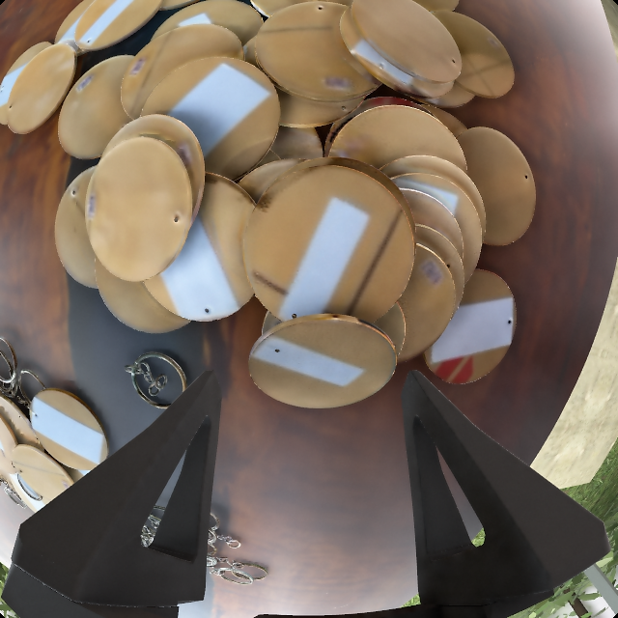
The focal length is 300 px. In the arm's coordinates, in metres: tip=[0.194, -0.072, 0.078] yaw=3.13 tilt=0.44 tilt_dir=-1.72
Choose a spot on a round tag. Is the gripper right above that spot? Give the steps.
Round tag: pixel (424, 42)
Where the gripper would land: (310, 377)
Gap right in the image ≈ 0.045 m
Gap up in the image ≈ 0.130 m
Image right, in the arm's axes = (cos(yaw), sin(yaw)) = (cos(3.13), sin(3.13)) = (-1.000, 0.012)
Image up, in the arm's axes = (-sin(yaw), cos(yaw)) = (-0.012, -1.000)
Move = gap right * image right + gap up * image up = 0.045 * (-1.000, 0.012) + 0.130 * (-0.012, -1.000) = (-0.047, -0.129) m
Goal = tip + move = (0.194, -0.072) + (-0.047, -0.129) = (0.147, -0.201) m
Length of the move = sqrt((-0.047)^2 + (-0.129)^2) = 0.137 m
Lined up (within 0.02 m)? 0.137 >= 0.02, so no
